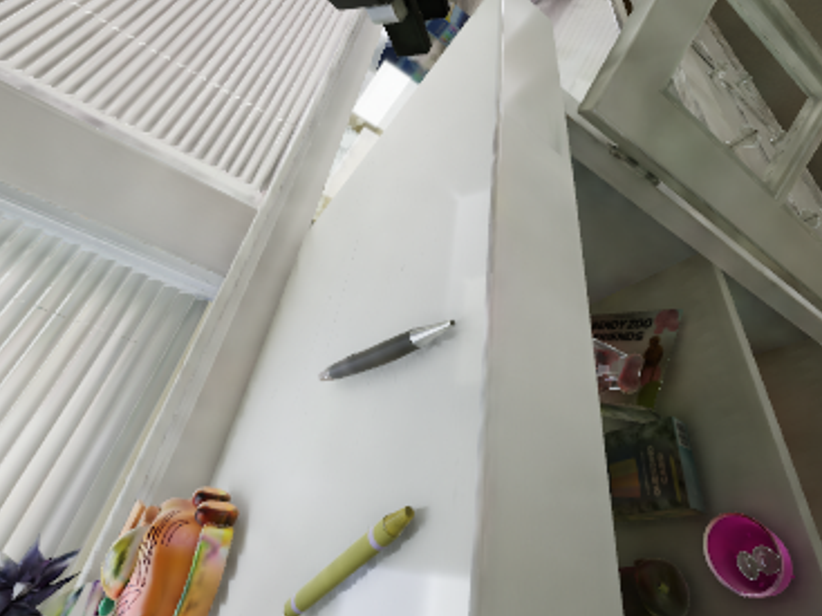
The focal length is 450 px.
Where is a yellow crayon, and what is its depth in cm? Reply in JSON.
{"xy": [334, 579], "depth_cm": 16.8}
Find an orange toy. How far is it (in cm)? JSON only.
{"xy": [169, 549], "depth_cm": 28.5}
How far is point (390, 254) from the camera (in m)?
0.301
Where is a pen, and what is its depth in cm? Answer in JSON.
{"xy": [408, 346], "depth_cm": 19.9}
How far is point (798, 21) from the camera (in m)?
0.423
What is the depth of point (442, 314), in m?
0.202
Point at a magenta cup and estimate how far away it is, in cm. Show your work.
Location: (722, 536)
Edge pixels: (721, 582), (772, 530)
Span in pixels = √((772 − 721)² + (582 − 530)²) = 73 px
Physical span ≈ 6.1 cm
Depth = focal length × physical span ÷ span in pixels = 450 × 6.1 ÷ 73 = 37.6 cm
